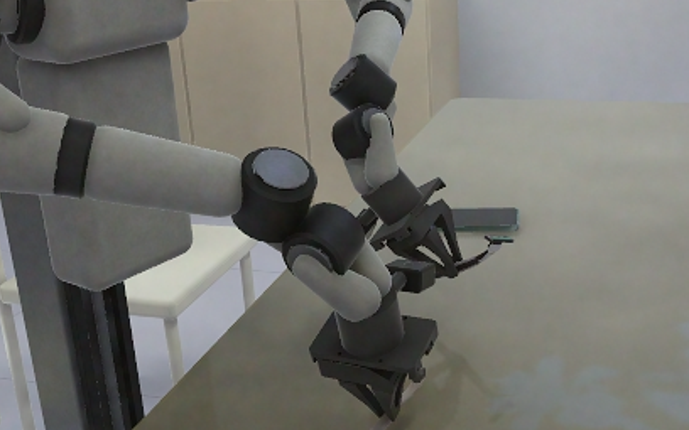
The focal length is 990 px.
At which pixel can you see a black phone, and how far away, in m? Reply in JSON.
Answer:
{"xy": [495, 223], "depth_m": 1.452}

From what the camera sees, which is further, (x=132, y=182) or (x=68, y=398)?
(x=68, y=398)

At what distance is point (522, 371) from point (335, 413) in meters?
0.211

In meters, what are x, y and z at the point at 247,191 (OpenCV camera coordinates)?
(-0.078, -0.019, 0.800)

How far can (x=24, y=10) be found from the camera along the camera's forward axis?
3.403 ft

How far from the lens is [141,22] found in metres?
1.124

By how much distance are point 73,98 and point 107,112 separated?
48 millimetres

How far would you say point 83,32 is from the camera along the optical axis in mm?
1068

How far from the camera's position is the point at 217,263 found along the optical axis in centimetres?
215.8

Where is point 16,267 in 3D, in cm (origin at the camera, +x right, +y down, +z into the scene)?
(-43.9, 7.0, 134.5)

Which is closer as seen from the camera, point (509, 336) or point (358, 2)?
point (509, 336)

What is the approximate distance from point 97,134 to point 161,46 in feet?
1.409

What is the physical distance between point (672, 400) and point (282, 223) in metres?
0.456

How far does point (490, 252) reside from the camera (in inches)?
44.21

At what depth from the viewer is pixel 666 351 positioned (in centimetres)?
107.8

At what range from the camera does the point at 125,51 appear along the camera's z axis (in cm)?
115.5

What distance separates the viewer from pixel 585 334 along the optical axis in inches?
44.42

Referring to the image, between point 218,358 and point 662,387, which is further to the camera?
point 218,358
